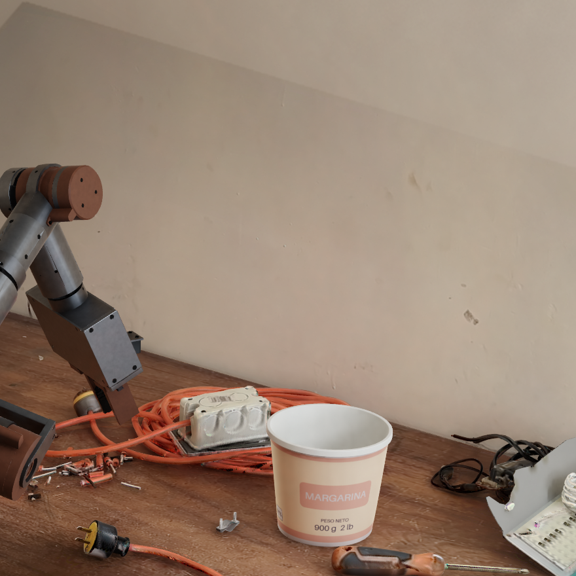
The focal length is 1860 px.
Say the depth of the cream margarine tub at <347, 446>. 7 ft.
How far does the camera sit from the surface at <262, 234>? 8 ft.
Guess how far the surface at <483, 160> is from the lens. 7 ft.
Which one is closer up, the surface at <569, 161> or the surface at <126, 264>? The surface at <569, 161>.
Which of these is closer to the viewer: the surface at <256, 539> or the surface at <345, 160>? The surface at <256, 539>.
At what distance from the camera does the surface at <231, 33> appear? 8 ft.
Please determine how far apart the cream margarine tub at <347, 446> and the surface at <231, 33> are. 2 ft.
